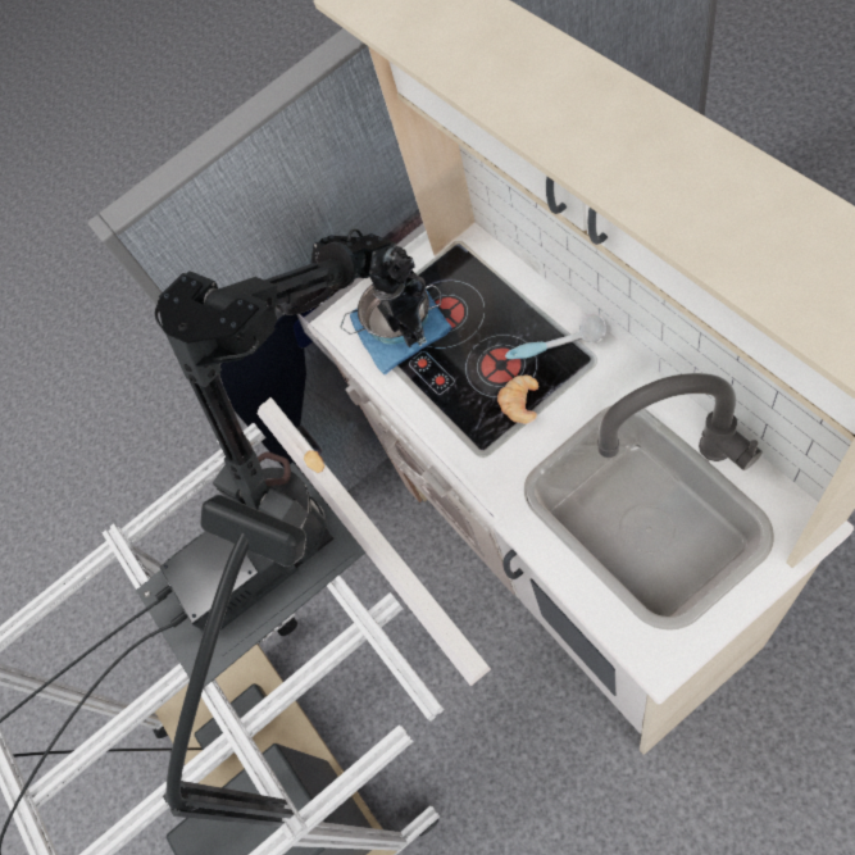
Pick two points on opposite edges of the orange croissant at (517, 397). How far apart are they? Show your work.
True span: about 5.9 cm
Endpoints: (516, 421), (518, 375)
Span in the image = sqrt((518 - 516)^2 + (421 - 375)^2) = 46 px
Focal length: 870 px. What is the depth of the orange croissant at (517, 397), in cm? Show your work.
Distance = focal length * true span / span in the image = 870 * 5.9 / 46 = 111.6 cm
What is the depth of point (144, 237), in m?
1.052
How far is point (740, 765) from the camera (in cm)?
140.2
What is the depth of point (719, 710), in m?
1.445
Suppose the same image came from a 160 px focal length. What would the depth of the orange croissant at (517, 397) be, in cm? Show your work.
Distance = focal length * true span / span in the image = 160 * 5.9 / 46 = 20.5 cm
